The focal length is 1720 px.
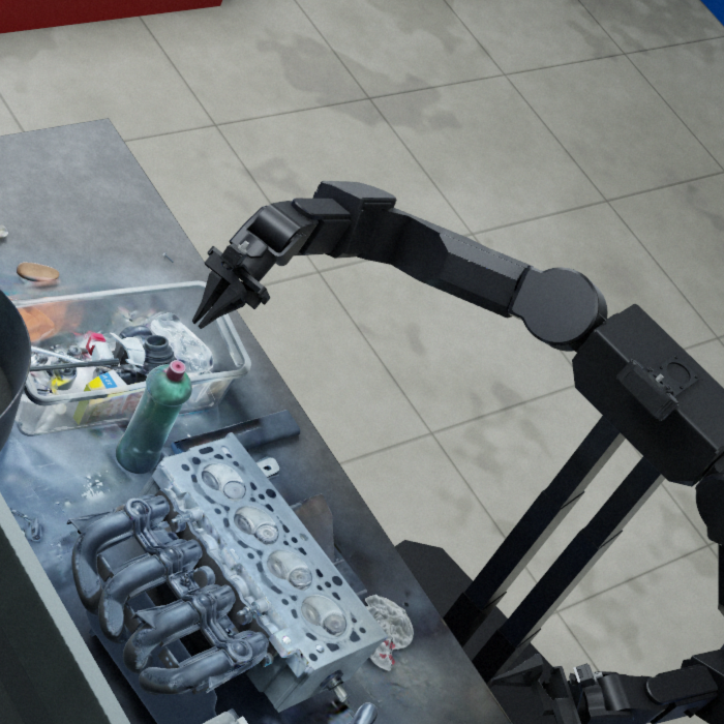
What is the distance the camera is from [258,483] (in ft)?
8.448

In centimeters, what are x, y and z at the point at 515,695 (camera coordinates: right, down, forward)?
(31.6, 68.7, 354.4)

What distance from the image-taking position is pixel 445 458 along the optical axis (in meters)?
4.226

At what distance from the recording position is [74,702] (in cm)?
108.3

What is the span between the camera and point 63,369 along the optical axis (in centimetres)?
274.9

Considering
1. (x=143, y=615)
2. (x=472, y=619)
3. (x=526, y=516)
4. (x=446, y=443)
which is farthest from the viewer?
(x=446, y=443)

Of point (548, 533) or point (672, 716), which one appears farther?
point (548, 533)

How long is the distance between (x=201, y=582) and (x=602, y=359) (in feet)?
2.264

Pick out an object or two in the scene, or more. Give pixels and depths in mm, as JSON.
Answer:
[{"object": "green bottle", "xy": [163, 409], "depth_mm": 2605}]

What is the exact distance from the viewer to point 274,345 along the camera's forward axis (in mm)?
4254

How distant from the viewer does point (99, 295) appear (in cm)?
276.9

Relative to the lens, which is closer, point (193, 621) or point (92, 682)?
point (92, 682)

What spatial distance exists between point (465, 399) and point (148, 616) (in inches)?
84.19

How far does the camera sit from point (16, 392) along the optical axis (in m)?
2.585

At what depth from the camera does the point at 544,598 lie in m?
3.068

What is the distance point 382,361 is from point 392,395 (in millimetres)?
108

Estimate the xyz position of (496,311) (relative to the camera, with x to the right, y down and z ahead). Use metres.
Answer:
(0.211, -0.078, 2.696)

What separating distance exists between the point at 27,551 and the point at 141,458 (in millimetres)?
1561
